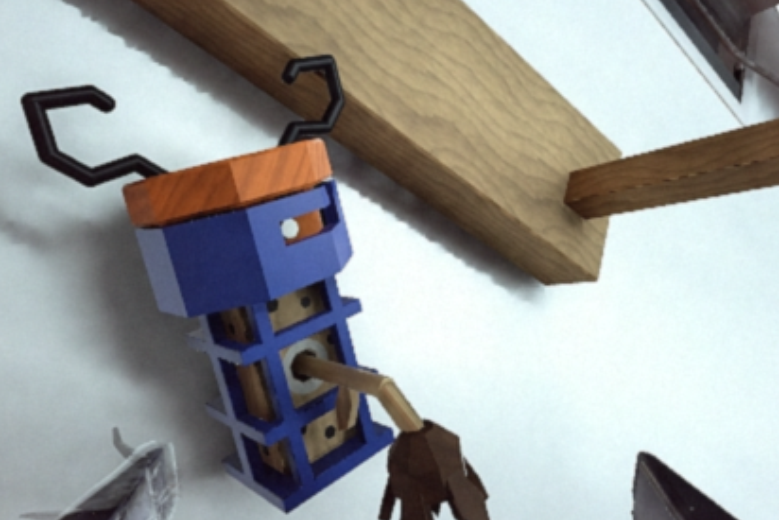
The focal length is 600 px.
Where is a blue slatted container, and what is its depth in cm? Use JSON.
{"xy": [233, 271], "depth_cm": 14.7}
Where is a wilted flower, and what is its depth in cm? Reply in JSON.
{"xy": [426, 460], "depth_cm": 13.2}
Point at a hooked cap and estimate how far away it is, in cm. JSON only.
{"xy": [171, 188], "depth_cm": 14.5}
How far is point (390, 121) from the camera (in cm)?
20.7
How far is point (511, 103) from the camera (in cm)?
24.8
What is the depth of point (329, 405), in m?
0.165
